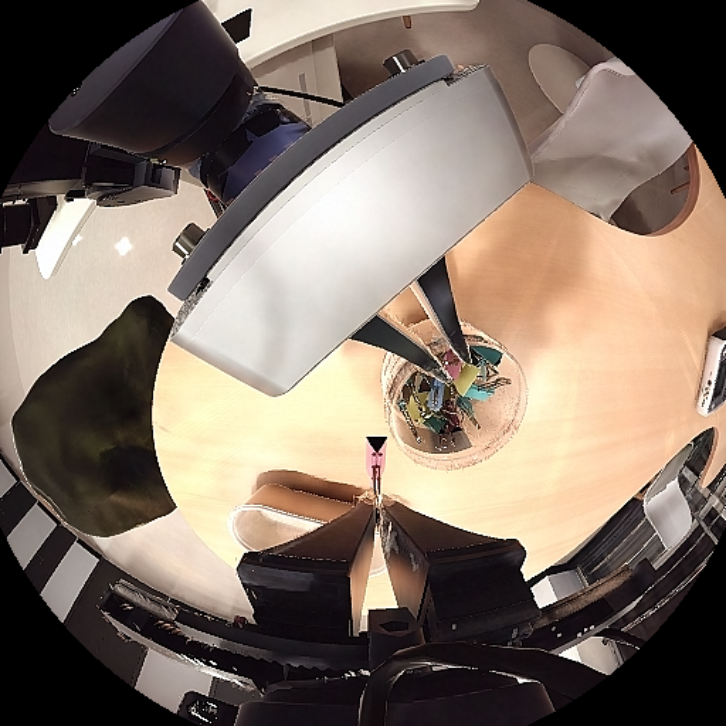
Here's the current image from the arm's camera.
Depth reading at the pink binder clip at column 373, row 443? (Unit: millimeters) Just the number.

145

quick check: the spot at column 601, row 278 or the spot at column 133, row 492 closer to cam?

spot at column 601, row 278

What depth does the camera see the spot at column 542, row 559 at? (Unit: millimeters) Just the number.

374

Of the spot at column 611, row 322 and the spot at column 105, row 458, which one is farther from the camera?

spot at column 105, row 458

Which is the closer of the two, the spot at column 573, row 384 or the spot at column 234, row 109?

spot at column 234, row 109

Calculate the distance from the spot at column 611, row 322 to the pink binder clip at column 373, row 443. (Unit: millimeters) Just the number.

285

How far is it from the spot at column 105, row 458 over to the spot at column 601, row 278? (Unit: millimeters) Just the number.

873

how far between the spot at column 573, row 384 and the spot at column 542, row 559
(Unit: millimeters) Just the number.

429

